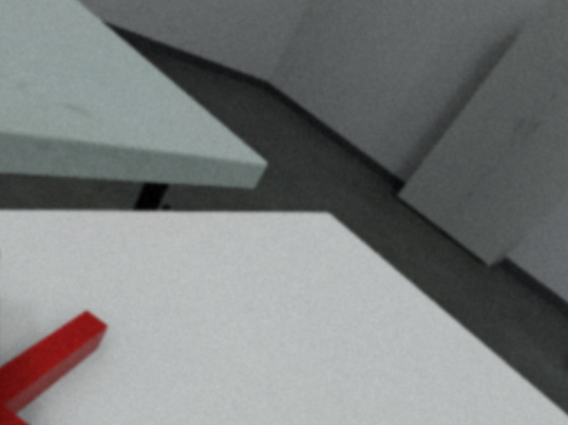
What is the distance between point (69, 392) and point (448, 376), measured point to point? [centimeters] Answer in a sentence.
Taking depth into account, point (69, 392) and point (448, 376) are 26.8 centimeters apart.

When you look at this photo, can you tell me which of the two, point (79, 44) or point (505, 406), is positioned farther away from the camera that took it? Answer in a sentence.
Of point (79, 44) and point (505, 406), the camera is farther from point (79, 44).

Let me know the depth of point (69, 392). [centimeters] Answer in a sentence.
Point (69, 392) sits 15.5 centimeters from the camera.

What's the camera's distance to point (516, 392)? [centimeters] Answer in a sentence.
Point (516, 392) lies at roughly 37.3 centimeters from the camera.

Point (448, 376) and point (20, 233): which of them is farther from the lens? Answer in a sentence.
Of the two, point (448, 376) and point (20, 233), the farther is point (448, 376).

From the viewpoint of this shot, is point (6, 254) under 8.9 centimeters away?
nope

